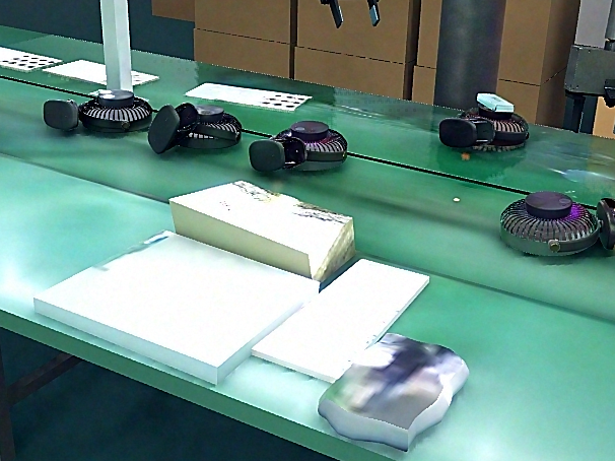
What's the spatial distance between the black fan at (536, 227) and the thin white slab at (359, 299)? Use m. No need to be exact. Format: JSON
Answer: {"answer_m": 0.3}
What's the spatial distance between the spot at (35, 179) and the spot at (426, 196)? Use m. No need to be exact. Format: JSON
Answer: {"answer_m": 0.7}
What's the spatial distance between the spot at (20, 76) and the spot at (177, 189)? Use m. No need to be exact. Format: JSON
Answer: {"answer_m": 0.9}
What's the spatial distance between the spot at (8, 71) and the spot at (489, 418)? Use m. No need to be exact. Format: JSON
Answer: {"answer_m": 1.7}
In terms of distance to the camera, which is greater: the spot at (8, 71) or the thin white slab at (359, 299)? Format: JSON
Answer: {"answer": "spot at (8, 71)"}
For this image, determine the depth of the black fan at (536, 227). Use m. No need to be exact. Format: JSON
Answer: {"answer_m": 1.4}
